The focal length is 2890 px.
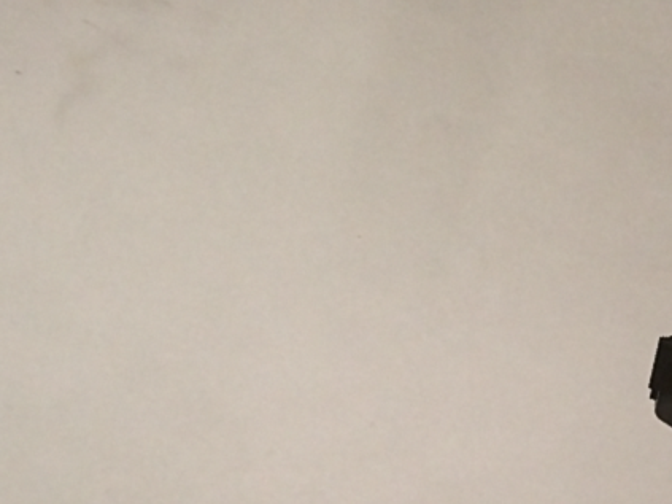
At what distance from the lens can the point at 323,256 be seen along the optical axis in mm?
971

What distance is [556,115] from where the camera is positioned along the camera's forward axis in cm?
105.0

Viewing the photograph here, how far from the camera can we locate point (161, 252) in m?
0.961

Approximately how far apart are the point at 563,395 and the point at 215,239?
5.11 inches

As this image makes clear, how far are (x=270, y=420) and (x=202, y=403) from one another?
0.88 inches

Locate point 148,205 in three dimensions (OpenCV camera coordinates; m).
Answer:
(-0.064, -0.016, 0.979)

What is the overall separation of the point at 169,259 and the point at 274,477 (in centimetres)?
10.5

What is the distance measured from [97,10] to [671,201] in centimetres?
22.2

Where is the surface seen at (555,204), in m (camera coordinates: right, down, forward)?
(0.076, -0.017, 1.009)

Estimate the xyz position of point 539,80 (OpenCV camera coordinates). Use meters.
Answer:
(0.075, -0.063, 1.066)

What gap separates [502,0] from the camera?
43.41 inches

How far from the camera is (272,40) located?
3.487 ft

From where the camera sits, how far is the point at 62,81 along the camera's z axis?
1026 mm

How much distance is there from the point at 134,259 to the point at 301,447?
0.327ft

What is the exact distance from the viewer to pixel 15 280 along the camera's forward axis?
3.085 ft

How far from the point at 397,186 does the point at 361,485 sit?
0.496ft

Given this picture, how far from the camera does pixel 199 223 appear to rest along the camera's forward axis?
97.6 cm

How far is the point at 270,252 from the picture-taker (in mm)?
969
